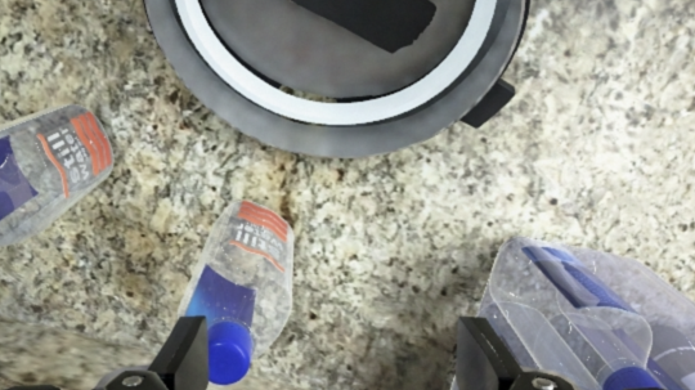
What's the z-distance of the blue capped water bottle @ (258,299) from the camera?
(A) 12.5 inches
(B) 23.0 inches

(A) 12.5 inches

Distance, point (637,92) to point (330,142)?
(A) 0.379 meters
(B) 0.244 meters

(B) 0.244 meters

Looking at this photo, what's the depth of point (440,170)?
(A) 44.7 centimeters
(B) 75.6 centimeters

(A) 44.7 centimeters

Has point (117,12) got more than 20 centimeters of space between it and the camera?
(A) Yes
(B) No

(A) Yes

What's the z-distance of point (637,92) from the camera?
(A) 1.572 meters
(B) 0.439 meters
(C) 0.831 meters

(B) 0.439 meters

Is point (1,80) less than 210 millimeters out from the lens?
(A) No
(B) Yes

(A) No

